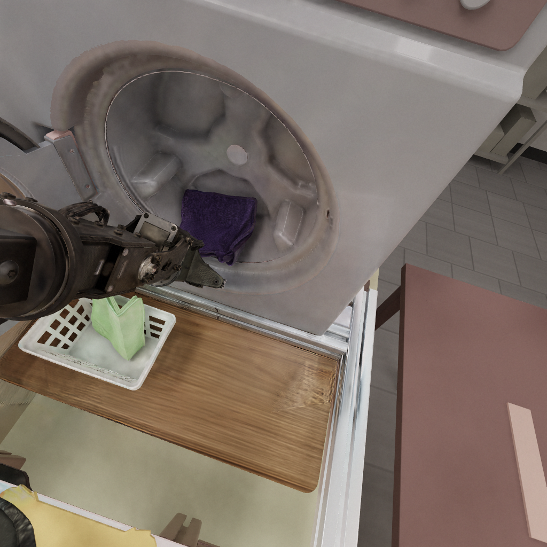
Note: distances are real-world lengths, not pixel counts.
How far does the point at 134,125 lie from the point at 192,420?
1.190ft

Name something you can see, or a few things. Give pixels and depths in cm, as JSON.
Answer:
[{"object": "green towel", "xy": [122, 328], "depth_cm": 35.1}, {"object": "white basket", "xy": [94, 354], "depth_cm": 40.3}, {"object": "purple towel", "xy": [230, 216], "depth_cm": 41.2}]

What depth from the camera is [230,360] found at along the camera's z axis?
1.415 ft

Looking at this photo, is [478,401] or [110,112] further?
[478,401]

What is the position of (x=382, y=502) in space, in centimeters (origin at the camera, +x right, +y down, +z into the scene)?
(40.5, 85.5, 109.8)

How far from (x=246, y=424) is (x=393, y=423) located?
112.1 centimetres

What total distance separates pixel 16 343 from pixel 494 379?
2.825ft

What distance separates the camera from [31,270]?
109mm

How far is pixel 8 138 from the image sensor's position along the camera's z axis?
236 mm

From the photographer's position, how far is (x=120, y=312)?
0.339 meters

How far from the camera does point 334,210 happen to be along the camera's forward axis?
24.4 centimetres

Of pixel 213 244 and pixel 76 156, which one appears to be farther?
pixel 213 244

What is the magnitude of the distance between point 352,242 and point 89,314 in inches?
14.91

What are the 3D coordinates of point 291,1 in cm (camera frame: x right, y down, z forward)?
(1.0, -14.7, 16.0)

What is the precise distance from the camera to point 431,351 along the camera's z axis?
641 mm

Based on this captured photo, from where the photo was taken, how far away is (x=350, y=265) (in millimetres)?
291

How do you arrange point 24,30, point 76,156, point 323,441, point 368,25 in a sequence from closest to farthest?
point 368,25
point 24,30
point 76,156
point 323,441

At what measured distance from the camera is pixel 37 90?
0.750 ft
